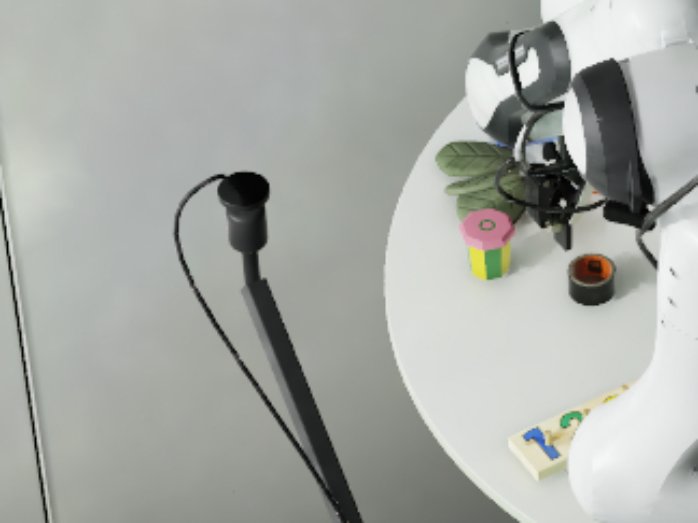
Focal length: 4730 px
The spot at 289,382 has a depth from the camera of 4.00 m.
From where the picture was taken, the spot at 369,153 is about 5.05 m away.
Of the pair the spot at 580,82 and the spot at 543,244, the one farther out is the spot at 543,244.
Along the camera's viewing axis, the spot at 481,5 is 5.01 m out.
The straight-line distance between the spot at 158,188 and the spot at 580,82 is 1.30 m.
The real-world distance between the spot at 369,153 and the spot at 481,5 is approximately 0.20 m.
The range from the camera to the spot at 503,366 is 4.41 m.
